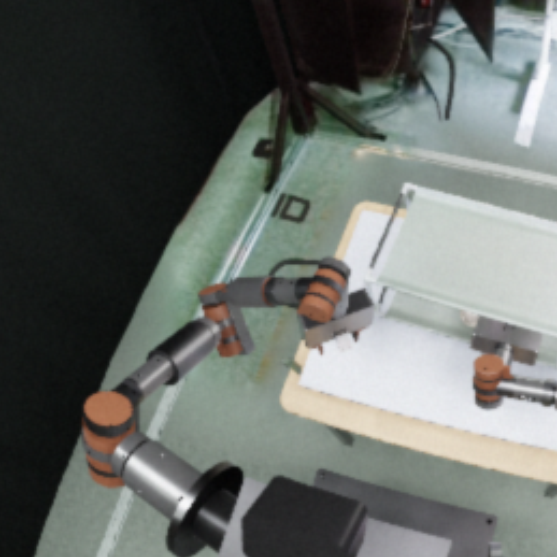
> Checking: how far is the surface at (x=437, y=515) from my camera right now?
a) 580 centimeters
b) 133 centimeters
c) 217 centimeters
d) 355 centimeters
b
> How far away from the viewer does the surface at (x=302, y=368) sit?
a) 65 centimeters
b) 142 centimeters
b
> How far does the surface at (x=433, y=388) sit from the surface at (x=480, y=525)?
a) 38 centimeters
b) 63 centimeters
a
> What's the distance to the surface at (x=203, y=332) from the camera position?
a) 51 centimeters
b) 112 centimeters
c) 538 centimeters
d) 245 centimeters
b
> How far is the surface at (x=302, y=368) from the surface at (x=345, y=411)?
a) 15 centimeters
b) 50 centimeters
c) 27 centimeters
a
